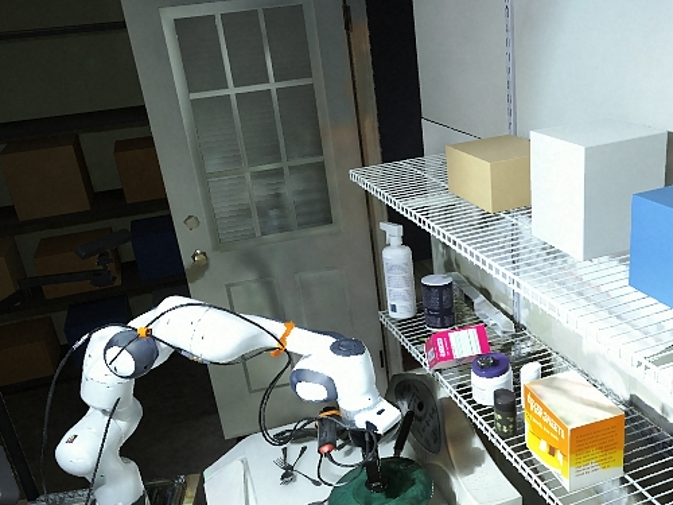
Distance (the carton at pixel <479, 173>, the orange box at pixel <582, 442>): 0.6 metres.
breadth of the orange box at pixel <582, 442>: 0.2 metres.
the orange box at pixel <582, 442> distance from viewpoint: 1.3 metres.
